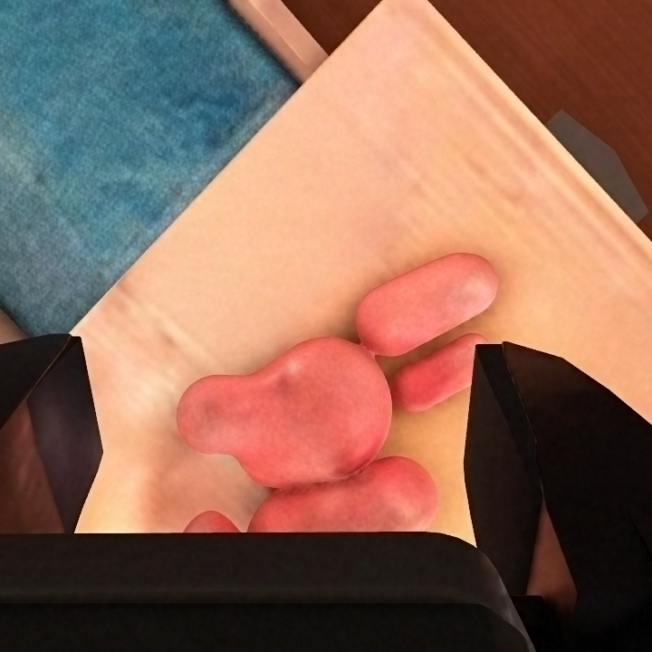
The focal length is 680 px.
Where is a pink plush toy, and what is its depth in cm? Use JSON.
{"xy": [305, 407], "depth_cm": 12.4}
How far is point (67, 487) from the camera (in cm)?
8.6
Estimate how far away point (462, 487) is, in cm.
15.9
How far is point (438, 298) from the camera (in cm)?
13.4
